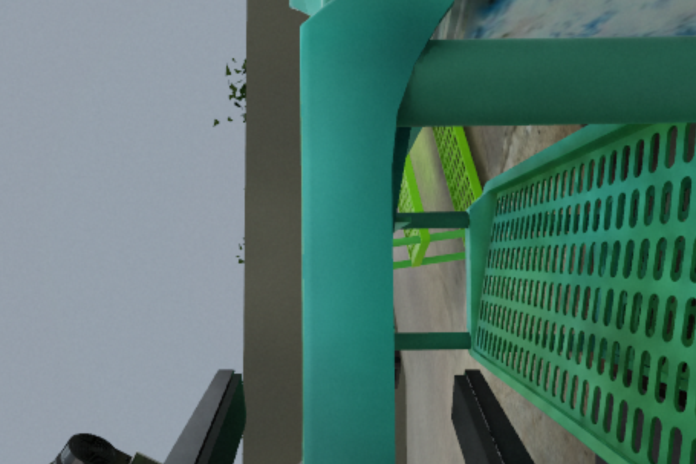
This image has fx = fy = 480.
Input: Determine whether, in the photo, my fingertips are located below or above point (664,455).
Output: Above.
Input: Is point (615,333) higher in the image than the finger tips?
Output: Yes.
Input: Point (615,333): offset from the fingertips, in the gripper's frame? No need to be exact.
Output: Right 18 cm, down 8 cm and forward 18 cm.
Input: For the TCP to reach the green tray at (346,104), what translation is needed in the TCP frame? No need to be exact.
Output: Left 0 cm, up 8 cm and forward 1 cm.
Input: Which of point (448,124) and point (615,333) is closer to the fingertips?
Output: Point (448,124).
